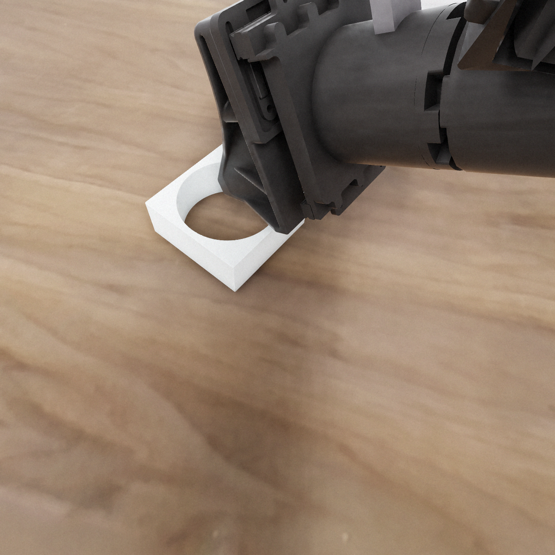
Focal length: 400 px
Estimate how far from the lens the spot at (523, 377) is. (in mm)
Around 229 millimeters
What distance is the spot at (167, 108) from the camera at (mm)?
Around 329 millimeters
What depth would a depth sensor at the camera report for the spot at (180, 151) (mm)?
Around 305 millimeters
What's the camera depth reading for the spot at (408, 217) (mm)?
Around 284 millimeters
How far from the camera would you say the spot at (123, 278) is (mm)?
Around 248 millimeters
